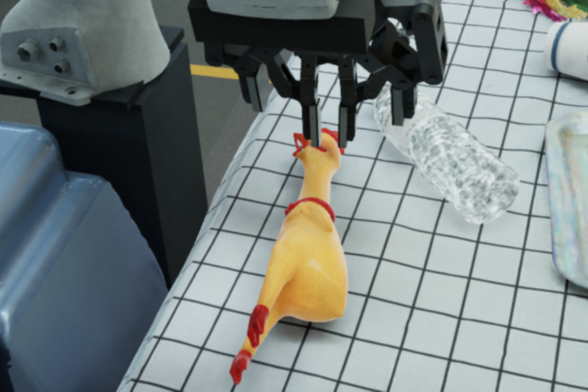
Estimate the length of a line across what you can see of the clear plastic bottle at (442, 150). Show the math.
True size ≈ 5.9 cm
Edge pixels: (421, 175), (463, 127)
Apparent size = √((463 − 421)² + (175 − 127)²) = 64 px
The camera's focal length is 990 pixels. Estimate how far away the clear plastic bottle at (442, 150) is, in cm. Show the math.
Distance = focal length × true size ÷ apparent size = 990 × 5.9 ÷ 64 = 91.3 cm
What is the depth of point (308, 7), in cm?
46.7
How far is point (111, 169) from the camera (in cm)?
119.7
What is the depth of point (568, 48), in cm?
103.2
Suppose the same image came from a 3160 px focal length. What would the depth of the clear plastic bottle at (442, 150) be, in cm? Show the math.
Distance = focal length × true size ÷ apparent size = 3160 × 5.9 ÷ 64 = 291.3 cm
